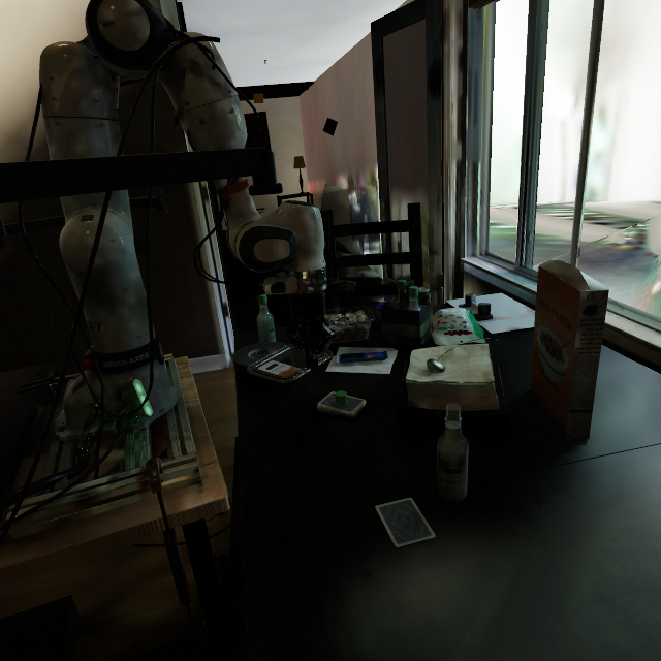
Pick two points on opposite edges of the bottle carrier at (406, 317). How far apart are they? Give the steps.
True size ≈ 17.4 cm
Edges: (406, 284), (406, 346)
Apparent size = 346 - 284 = 62 px
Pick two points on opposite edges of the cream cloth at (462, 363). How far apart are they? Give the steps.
True size ≈ 16.5 cm
Edges: (410, 363), (491, 363)
Apparent size = 491 - 410 = 81 px
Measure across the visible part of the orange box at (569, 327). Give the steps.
True size ≈ 31.3 cm
Edges: (561, 433), (574, 266)
Apparent size = √((574 - 561)² + (433 - 266)²) = 168 px
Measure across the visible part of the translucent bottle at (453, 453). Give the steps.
True size ≈ 4.7 cm
Edges: (437, 453), (468, 453)
Apparent size = 468 - 437 = 31 px
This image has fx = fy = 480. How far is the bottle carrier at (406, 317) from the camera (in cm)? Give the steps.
Distance from the camera = focal length · true size / apparent size = 480 · 17.4 / 62 = 134.7 cm
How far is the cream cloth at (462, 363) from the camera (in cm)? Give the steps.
Distance from the camera = focal length · true size / apparent size = 480 · 16.5 / 81 = 97.8 cm
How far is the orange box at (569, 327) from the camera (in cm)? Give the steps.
Distance from the camera = focal length · true size / apparent size = 480 · 31.3 / 168 = 89.4 cm
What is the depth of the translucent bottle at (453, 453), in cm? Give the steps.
Distance from the camera = focal length · true size / apparent size = 480 · 4.7 / 31 = 72.8 cm
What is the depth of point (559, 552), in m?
0.657
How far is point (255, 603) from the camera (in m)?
0.618
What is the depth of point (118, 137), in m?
0.784
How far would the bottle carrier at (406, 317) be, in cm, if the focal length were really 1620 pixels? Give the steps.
Distance from the camera = focal length · true size / apparent size = 1620 · 17.4 / 62 = 454.6 cm
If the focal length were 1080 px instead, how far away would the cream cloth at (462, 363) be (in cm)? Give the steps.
Distance from the camera = focal length · true size / apparent size = 1080 · 16.5 / 81 = 220.0 cm
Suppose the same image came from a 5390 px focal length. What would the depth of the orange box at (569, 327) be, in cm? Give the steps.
Distance from the camera = focal length · true size / apparent size = 5390 · 31.3 / 168 = 1004.2 cm
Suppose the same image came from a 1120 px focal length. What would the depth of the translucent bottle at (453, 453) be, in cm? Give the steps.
Distance from the camera = focal length · true size / apparent size = 1120 · 4.7 / 31 = 169.8 cm
